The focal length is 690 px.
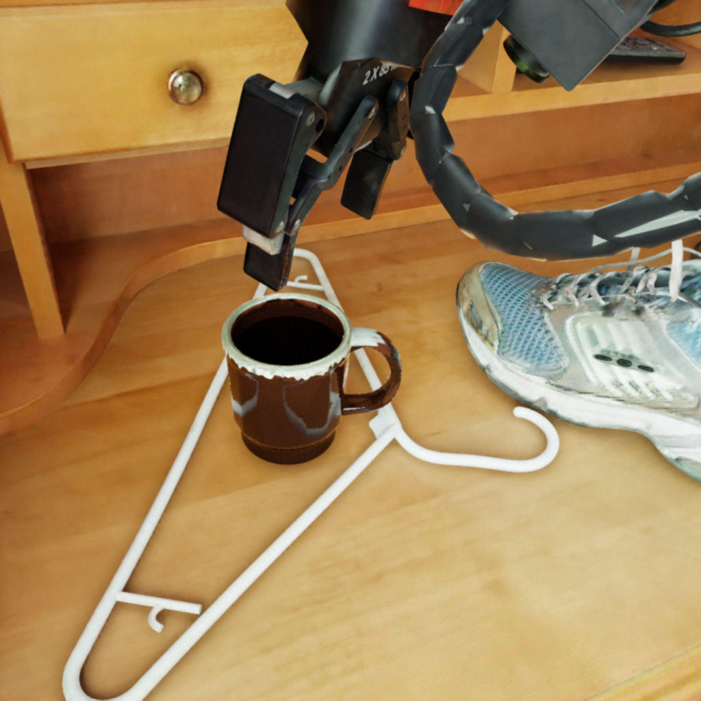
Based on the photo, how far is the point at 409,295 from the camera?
23.15 inches

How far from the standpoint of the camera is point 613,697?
1.079ft

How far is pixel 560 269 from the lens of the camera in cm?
63.4

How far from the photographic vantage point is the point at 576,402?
457 millimetres

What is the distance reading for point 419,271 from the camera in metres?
0.620

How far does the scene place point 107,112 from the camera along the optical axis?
1.311 ft

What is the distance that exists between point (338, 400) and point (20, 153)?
23.0cm

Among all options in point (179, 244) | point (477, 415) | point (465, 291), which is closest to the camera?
point (477, 415)

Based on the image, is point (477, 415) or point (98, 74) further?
point (477, 415)

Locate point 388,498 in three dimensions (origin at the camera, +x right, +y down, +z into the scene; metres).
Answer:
(0.023, 0.088, 0.414)

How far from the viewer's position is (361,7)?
25.3 cm

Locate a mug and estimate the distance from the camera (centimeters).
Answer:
[291,397], 38.6 centimeters

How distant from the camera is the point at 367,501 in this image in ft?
1.349

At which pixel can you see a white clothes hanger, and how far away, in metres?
[383, 430], 0.451 metres

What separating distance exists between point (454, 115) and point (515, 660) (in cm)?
37.4

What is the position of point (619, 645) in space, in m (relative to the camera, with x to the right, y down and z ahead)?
(0.134, 0.148, 0.346)

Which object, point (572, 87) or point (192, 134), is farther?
point (192, 134)

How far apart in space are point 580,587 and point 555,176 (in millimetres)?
503

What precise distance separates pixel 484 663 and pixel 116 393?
29.2 cm
